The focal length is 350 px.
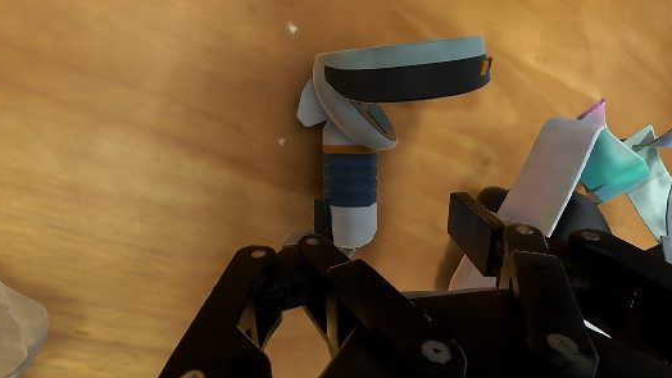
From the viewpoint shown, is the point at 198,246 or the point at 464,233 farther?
the point at 198,246

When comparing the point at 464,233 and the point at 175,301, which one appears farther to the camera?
the point at 175,301

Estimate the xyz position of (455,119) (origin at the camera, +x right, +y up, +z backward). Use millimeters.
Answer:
(91, 53, -275)

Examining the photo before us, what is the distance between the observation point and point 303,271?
0.376 ft

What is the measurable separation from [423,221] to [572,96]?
0.18m

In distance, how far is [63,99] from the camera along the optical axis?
0.17 m

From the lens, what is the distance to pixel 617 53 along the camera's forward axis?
1.122ft

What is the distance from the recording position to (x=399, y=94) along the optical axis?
15.6 cm

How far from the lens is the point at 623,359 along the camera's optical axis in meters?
0.08

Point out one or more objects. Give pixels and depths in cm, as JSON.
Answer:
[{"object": "hand controller", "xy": [331, 96], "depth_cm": 17.8}]

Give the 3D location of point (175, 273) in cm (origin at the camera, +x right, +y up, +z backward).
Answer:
(-9.7, -5.0, -20.2)

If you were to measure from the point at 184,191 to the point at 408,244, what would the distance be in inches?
6.40

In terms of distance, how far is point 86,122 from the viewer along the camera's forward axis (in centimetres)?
17.9

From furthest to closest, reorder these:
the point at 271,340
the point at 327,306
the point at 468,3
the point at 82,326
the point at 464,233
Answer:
the point at 468,3 → the point at 271,340 → the point at 82,326 → the point at 464,233 → the point at 327,306

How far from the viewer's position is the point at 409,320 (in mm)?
79

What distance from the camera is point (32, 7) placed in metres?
0.17

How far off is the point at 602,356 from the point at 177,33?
0.736 feet

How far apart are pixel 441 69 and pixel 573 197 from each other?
0.11m
